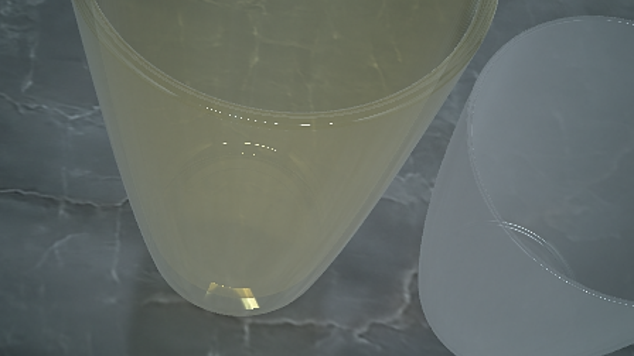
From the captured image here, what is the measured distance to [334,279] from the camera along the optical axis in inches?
11.79

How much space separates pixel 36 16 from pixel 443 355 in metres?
0.18

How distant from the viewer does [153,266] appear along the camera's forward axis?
11.53 inches

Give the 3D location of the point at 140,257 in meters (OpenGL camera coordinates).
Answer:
(-0.055, -0.025, -0.294)

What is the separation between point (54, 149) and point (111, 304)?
0.06 metres

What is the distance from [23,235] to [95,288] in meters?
0.03

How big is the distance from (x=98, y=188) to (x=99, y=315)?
0.140 ft

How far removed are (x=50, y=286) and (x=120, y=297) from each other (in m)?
0.02

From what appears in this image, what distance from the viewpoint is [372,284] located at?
0.30m

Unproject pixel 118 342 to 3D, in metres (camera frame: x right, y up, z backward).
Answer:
(-0.059, -0.049, -0.281)

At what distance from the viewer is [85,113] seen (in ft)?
1.03

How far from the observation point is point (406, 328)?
0.29 meters

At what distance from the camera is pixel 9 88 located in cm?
31.4

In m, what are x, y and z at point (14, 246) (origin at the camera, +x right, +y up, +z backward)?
(-0.093, -0.021, -0.290)

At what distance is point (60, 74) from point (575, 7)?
0.636 ft

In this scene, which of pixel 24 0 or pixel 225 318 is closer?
pixel 225 318

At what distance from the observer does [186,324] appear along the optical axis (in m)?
0.29

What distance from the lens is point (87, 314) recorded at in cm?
28.3

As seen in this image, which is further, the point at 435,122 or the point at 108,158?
the point at 435,122

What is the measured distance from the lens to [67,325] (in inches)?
11.05

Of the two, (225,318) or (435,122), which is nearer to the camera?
(225,318)
